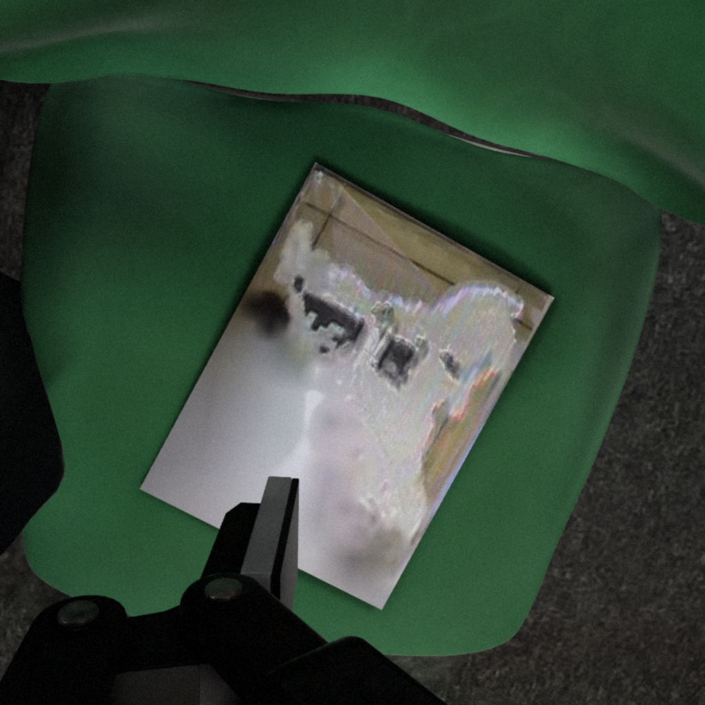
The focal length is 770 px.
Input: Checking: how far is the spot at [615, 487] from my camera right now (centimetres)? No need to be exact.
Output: 112 centimetres
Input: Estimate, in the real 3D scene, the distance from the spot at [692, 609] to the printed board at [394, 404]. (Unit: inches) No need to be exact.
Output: 33 inches
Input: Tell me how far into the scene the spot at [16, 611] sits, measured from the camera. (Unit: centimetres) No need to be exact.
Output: 112 centimetres
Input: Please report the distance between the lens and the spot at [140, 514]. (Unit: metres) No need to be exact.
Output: 0.61 metres
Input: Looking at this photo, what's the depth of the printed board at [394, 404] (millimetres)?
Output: 610 millimetres
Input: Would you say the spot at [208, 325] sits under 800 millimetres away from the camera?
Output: yes
